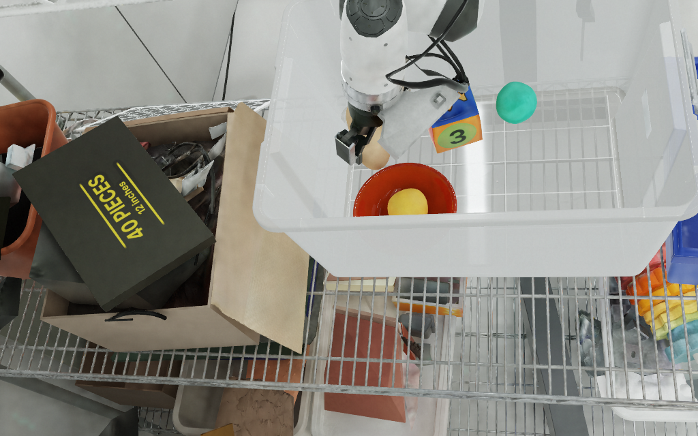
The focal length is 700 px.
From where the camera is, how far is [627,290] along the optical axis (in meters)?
1.401

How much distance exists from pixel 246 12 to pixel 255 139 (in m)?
1.505

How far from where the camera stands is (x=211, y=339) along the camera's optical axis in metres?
1.066

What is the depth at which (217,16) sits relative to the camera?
2323 mm

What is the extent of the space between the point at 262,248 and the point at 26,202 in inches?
17.25

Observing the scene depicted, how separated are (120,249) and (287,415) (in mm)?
604

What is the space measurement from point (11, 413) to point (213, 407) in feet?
1.393

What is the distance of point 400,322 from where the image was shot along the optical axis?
139.7 centimetres

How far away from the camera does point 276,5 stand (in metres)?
2.426

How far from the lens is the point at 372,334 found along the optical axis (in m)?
1.340

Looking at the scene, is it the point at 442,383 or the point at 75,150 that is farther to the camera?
the point at 442,383

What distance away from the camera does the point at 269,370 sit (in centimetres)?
148.2

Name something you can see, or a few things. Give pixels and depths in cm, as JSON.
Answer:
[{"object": "teal ball", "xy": [517, 101], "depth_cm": 111.3}, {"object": "black box", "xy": [127, 223], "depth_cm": 93.9}]

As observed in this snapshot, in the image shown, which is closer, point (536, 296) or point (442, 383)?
point (536, 296)

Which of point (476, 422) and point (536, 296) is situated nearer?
point (536, 296)

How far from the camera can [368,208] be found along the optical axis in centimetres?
112.3

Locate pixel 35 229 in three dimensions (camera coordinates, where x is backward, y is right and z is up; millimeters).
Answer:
(-1091, -486, -17)

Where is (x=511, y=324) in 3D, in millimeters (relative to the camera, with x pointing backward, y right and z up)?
(-1744, 404, -265)
